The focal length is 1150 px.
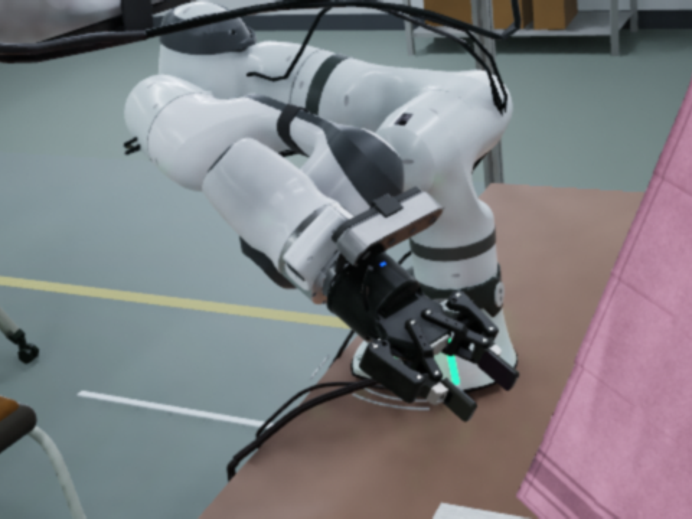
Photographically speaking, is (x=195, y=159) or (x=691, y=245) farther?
(x=195, y=159)

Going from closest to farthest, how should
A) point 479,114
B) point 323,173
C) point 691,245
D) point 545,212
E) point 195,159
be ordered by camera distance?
point 691,245, point 323,173, point 195,159, point 479,114, point 545,212

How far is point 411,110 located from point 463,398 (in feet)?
1.564

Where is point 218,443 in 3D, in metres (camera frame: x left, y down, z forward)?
(0.312, 0.449, 2.813)

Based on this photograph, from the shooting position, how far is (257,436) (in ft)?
4.970

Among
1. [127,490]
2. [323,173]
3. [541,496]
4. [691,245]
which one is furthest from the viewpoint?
[127,490]

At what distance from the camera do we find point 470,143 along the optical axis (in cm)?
138.9

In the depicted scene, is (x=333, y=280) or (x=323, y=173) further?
(x=323, y=173)

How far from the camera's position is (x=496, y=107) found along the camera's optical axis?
1.444 m

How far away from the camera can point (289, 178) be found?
3.597ft

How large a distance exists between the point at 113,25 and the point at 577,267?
1260 millimetres

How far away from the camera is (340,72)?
1456 mm

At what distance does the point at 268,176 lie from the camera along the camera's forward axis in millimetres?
1094

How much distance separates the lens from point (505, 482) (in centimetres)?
135.7

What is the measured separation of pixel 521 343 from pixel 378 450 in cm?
30.7

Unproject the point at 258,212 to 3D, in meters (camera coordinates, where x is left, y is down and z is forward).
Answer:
(0.082, -0.044, 1.086)

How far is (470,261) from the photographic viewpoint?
1.461 m

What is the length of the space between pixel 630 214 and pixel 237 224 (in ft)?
3.475

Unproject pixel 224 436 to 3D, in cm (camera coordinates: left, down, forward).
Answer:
(30.0, 43.5, 283.9)

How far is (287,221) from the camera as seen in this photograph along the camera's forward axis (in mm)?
1075

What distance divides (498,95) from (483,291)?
250 millimetres

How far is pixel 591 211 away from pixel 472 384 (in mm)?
614

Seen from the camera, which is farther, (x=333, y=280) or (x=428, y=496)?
(x=428, y=496)
